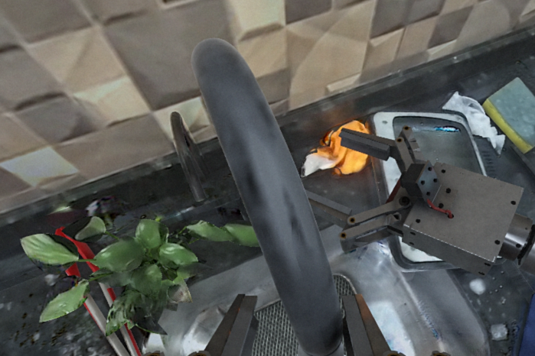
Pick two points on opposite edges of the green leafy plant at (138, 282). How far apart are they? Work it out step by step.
Actual size ~ 12.6 cm
Opposite edges: (137, 326), (140, 219)
Apparent size = sqrt((140 - 137)**2 + (326 - 219)**2) = 107 px
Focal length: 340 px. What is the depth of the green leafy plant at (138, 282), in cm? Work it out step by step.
Distance = focal length * actual size / apparent size = 340 * 12.6 / 107 = 40.0 cm
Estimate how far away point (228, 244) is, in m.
0.54
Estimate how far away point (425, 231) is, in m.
0.31
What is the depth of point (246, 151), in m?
0.14
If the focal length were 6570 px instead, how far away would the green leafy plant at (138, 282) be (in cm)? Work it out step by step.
Distance = focal length * actual size / apparent size = 6570 * 12.6 / 107 = 773.7 cm
